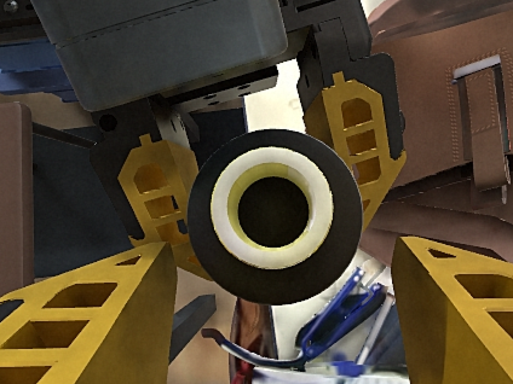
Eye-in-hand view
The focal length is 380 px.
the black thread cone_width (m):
0.036
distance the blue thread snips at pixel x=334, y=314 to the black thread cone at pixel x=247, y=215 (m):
0.251
